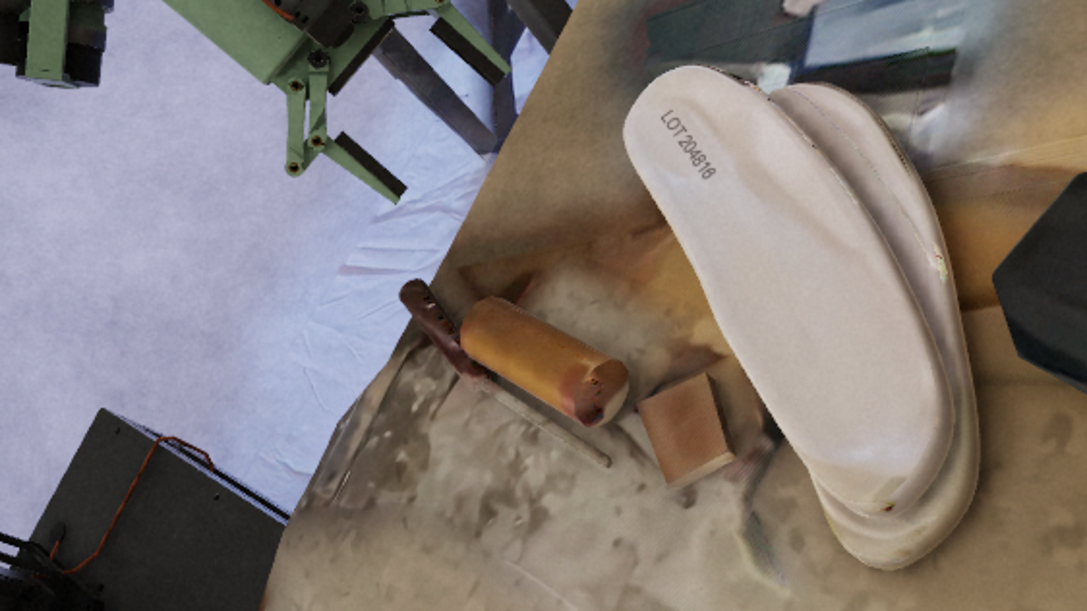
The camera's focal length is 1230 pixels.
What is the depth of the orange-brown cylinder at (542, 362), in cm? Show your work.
True size ~ 4.2 cm
Edge pixels: (527, 392), (560, 329)
Size in the image = sqrt((560 - 527)**2 + (392 - 329)**2) = 71 px
Distance = focal length * true size / size in the image = 1230 * 4.2 / 71 = 72.8 cm
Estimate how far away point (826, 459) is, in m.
0.569
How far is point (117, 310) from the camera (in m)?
2.336
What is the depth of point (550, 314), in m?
0.769
